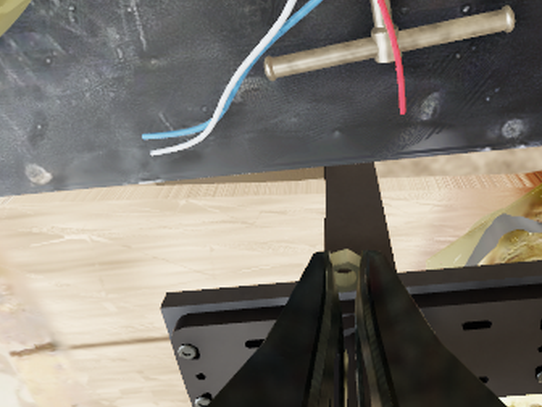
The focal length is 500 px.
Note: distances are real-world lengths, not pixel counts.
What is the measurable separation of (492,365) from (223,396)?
9.53 inches

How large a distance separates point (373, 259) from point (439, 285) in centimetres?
16.8

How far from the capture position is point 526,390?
26.6 centimetres

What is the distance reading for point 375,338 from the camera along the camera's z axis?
68mm

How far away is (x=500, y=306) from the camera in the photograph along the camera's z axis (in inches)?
9.35

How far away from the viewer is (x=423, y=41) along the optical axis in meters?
0.185

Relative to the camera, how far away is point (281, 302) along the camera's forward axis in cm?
26.1

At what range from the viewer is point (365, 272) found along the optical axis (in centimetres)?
9.2

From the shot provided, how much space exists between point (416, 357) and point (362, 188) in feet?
1.055

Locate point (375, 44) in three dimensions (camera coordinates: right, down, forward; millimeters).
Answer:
(41, -63, 188)

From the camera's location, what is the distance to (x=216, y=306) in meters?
0.266

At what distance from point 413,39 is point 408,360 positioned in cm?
15.3

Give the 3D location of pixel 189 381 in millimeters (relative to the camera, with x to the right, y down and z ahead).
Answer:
(-41, 94, 281)

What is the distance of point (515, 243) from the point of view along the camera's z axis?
43.9cm

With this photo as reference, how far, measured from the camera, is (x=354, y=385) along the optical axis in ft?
0.716

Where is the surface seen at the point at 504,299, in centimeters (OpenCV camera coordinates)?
(11.5, 4.7, 23.7)

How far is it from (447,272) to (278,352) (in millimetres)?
207

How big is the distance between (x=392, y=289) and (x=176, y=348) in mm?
207
